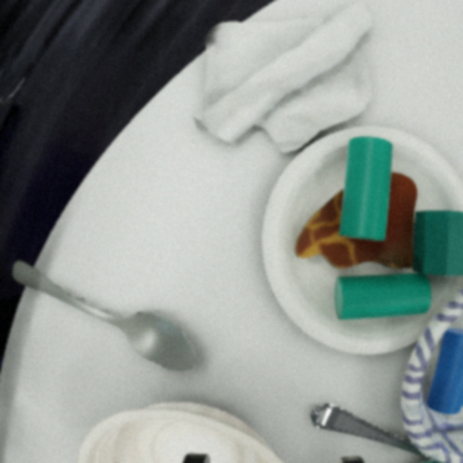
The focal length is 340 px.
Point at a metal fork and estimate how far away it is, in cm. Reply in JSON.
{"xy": [326, 416], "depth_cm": 22.8}
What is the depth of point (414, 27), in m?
0.231
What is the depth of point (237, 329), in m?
0.230
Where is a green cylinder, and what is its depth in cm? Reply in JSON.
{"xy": [370, 179], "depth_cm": 18.8}
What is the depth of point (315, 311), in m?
0.216
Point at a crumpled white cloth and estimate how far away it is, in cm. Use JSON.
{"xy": [234, 89], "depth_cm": 22.5}
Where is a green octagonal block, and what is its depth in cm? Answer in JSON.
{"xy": [437, 244], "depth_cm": 19.4}
